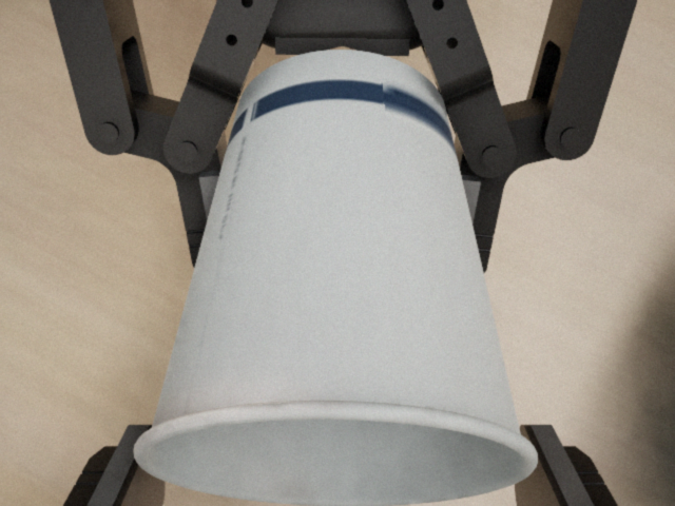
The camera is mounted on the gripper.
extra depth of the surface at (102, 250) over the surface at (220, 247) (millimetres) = 180
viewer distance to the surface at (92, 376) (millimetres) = 329
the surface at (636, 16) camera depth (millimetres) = 344
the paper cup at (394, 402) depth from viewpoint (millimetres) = 126
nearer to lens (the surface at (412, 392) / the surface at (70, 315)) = surface at (412, 392)
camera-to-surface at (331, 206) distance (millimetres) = 148
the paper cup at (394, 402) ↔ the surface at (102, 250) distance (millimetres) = 237
